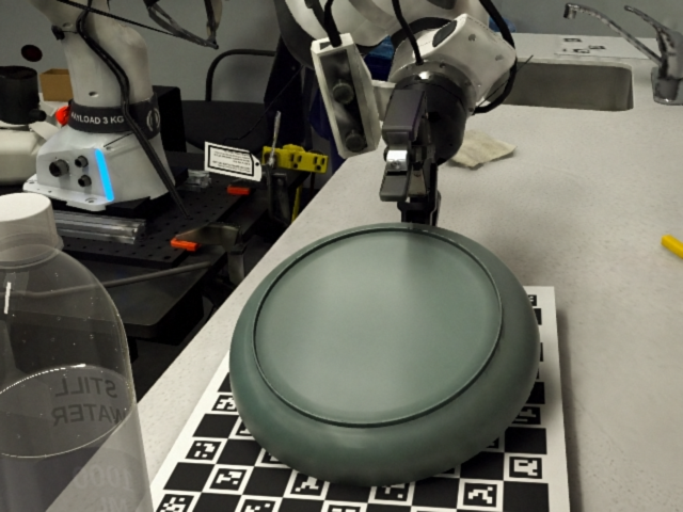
Distance from the tap lever located at (666, 41) to the towel located at (479, 144)? (Unit: m) Reply in plain English.
=> The distance is about 0.53 m.
how far away is the plate located at (368, 380) from the camera in this shot
(Unit: m) Reply in plain English.
=> It's about 0.59 m away.
Can you tell how far the tap spout located at (667, 67) is from the camera? (Unit: m) Reply in plain English.
=> Maybe 1.53 m.
Now determine: the towel located at (479, 144) or the tap lever located at (666, 41), which is farther from the camera? Reply in plain English.
=> My answer is the tap lever.
Of point (85, 244) and point (552, 10), is the latter farther from the camera? (yes/no)
=> yes
Give the depth of point (195, 242) relative to the camera. (Unit: m) Reply in plain English.
=> The camera is 1.12 m from point (195, 242).
How far is point (543, 94) beyond point (437, 115) as seen from the camera? (Unit: m) Reply in plain English.
=> About 1.10 m further away.
Of point (274, 65) and point (587, 421), which sits deeper in the scene? Reply in plain English.
=> Point (274, 65), it's more distant.
